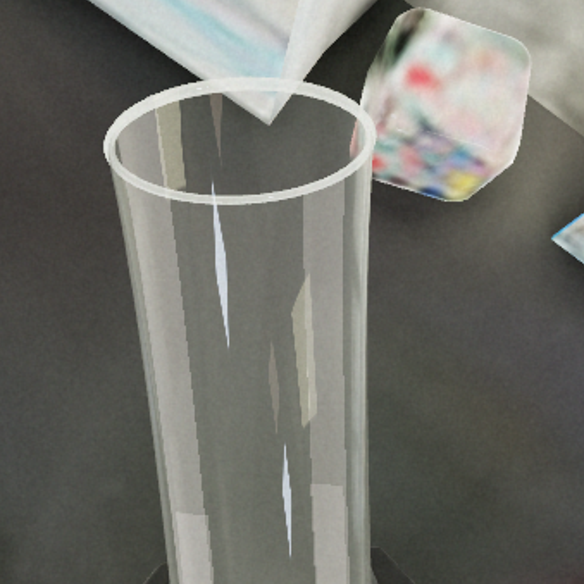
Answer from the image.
From the camera's viewpoint, is the clear drinking glass located at [235, 467] closer in than the small colourful box located at [443, 131]? (yes/no)
Yes
how far between the small colourful box located at [443, 131] and the surface at [469, 35]
Answer in metres. Reply in plain English.
The actual distance between the small colourful box located at [443, 131] and the surface at [469, 35] is close to 0.035 m.
What is the distance between the camera and the surface at [273, 47], in metres? Reply in plain English.
The scene depth at the surface at [273, 47] is 0.166 m.
How far away from the viewer does the surface at [476, 130] sit, in metres? Reply in plain English.
Measured from the camera, the surface at [476, 130] is 0.181 m away.
